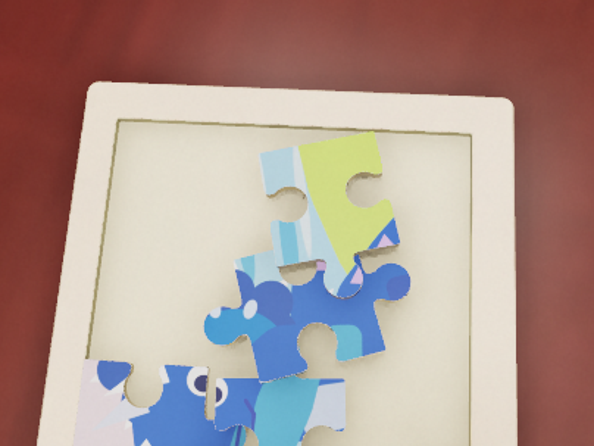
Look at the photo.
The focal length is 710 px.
Operator: Estimate how far from the lens point (393, 183) is. Use inches. A rough figure will do. Format: JSON
Robot: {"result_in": 7}
Operator: I need to know if point (387, 117) is closer than 16 inches to the camera. Format: JSON
Robot: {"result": true}
Operator: please estimate depth for point (578, 371)
Use inches. A rough figure will do. Format: JSON
Robot: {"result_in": 7}
